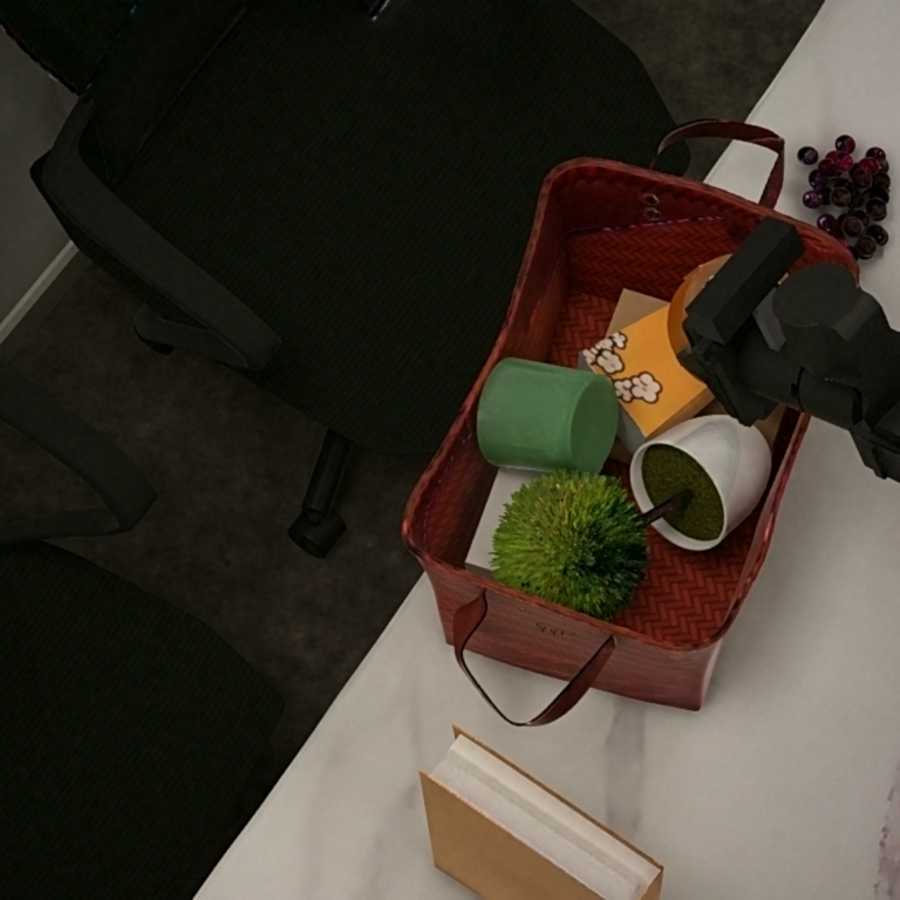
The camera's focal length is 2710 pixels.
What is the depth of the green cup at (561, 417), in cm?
211.0
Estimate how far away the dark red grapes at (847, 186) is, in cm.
226.9
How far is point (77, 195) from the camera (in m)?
2.35
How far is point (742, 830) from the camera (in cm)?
205.5
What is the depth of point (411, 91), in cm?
263.9
